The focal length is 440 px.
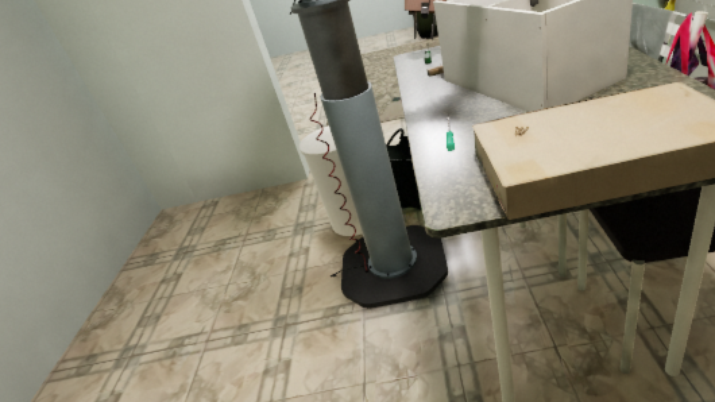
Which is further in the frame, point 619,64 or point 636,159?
point 619,64

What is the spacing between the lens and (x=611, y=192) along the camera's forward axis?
743mm

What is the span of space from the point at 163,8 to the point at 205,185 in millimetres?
1011

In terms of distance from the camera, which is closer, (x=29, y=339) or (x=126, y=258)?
(x=29, y=339)

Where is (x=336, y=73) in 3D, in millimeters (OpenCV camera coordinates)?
(-56, -396, 1375)

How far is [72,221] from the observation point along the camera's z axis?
221.7 cm

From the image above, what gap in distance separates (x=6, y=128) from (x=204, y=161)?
0.916 meters

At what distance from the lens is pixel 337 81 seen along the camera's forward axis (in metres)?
1.389

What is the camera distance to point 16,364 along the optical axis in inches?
71.98

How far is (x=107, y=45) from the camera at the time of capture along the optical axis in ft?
7.763

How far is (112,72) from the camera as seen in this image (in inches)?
96.15

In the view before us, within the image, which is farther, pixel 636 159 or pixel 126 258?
pixel 126 258

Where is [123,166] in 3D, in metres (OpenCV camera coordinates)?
(-1.289, -0.198, 2.649)

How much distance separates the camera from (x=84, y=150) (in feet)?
7.817

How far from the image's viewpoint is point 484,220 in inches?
31.40

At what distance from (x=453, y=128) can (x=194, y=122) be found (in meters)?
1.868

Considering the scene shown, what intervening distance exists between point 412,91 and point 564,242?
2.517ft

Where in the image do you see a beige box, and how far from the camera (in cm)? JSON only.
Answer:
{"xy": [660, 122], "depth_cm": 77.5}
